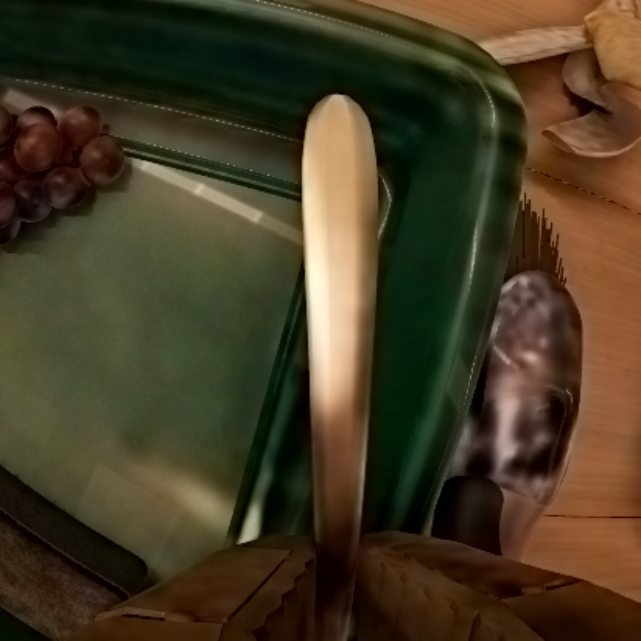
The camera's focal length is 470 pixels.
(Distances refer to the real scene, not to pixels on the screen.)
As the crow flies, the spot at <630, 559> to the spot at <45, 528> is 301 mm.
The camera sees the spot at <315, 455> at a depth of 78 mm.
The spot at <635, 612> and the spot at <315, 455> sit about 55 mm from each other.
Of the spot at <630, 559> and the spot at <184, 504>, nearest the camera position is the spot at <184, 504>.
